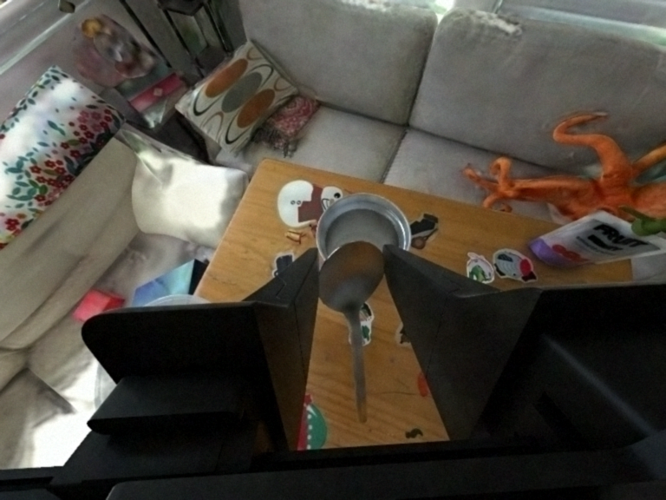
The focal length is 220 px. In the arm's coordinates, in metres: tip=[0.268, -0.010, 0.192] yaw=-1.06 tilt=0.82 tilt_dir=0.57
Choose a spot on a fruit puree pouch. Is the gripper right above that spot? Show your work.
Fruit puree pouch: pixel (591, 241)
Where the gripper would land: (346, 304)
Offset right in the image ≈ 0.296 m
Offset up in the image ≈ 0.049 m
Image right, in the arm's axes = (cos(yaw), sin(yaw)) = (cos(-1.06), sin(-1.06)) = (0.489, -0.872)
Image up, in the arm's axes = (-sin(yaw), cos(yaw)) = (0.872, 0.489)
Move = offset right × image right + offset up × image up = 0.296 × (0.489, -0.872) + 0.049 × (0.872, 0.489) = (0.187, -0.234) m
New position = tip + move = (0.268, -0.010) + (0.187, -0.234) = (0.455, -0.244) m
Length of the move = √(0.187² + (-0.234)²) = 0.300 m
Lined up (within 0.02 m)? 0.300 ≥ 0.02, so no
